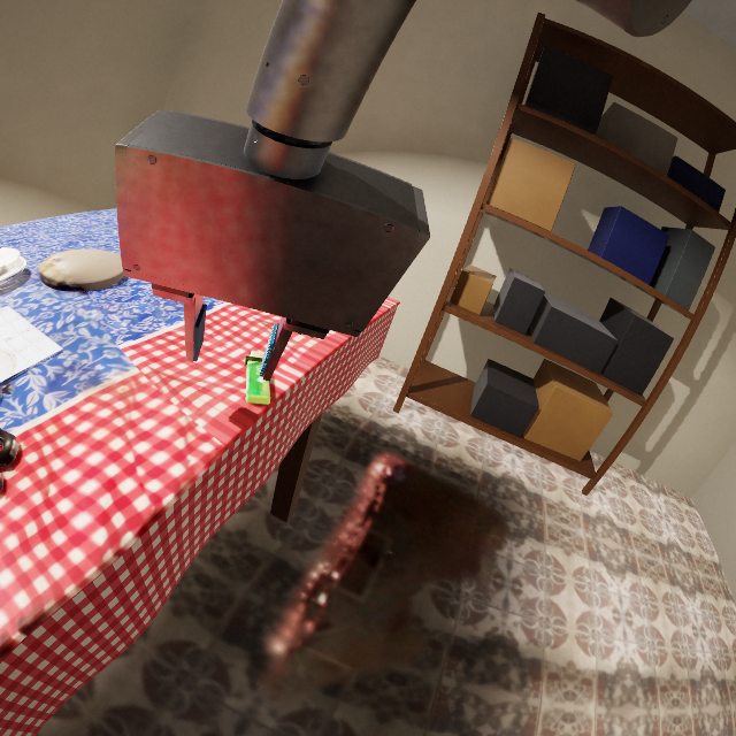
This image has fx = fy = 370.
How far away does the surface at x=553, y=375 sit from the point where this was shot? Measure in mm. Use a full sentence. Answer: From the lens, the surface at x=553, y=375 is about 1504 millimeters away.
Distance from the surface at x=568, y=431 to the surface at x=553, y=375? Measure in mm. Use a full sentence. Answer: The segment joining the surface at x=553, y=375 and the surface at x=568, y=431 has a length of 263 millimeters.
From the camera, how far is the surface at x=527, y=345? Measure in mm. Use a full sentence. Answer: By my estimate, the surface at x=527, y=345 is 1339 millimeters from the camera.
